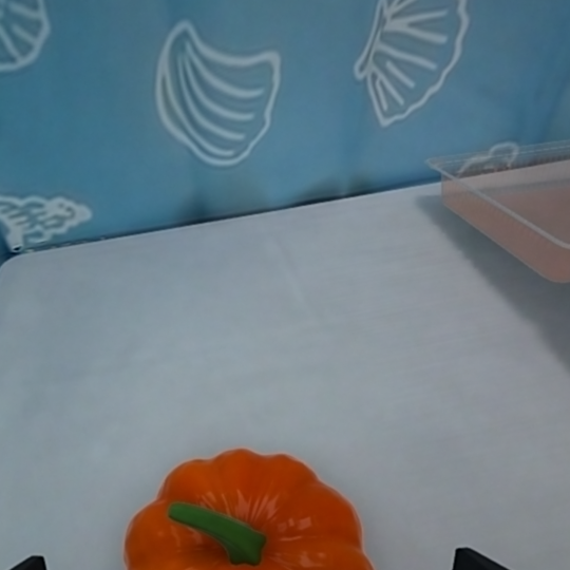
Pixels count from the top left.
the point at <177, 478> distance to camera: 13.3 cm
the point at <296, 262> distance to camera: 34.2 cm
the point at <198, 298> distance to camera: 30.3 cm
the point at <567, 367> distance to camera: 25.4 cm
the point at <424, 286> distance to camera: 31.6 cm
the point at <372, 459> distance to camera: 19.9 cm
